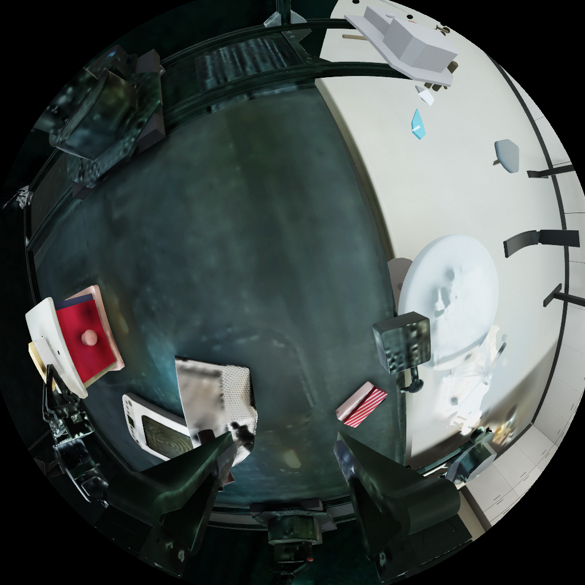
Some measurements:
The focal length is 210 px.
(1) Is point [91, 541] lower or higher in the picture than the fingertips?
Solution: Lower.
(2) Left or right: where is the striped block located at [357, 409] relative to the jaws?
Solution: Right.
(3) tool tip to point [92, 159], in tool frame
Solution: Left by 11.1 inches, up by 10.4 inches, forward by 3.5 inches.
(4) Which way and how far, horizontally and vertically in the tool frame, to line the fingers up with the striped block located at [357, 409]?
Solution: Right by 3.7 inches, down by 3.9 inches.
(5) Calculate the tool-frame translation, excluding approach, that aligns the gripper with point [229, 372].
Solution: Left by 3.1 inches, down by 1.4 inches.
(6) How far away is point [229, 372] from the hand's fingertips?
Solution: 7.0 inches.
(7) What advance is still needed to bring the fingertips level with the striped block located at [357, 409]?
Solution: 6.1 inches.
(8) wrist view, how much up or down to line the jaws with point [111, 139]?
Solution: Up by 10.9 inches.
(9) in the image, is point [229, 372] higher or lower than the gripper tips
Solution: Higher.
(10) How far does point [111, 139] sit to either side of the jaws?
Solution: Left by 9.4 inches.
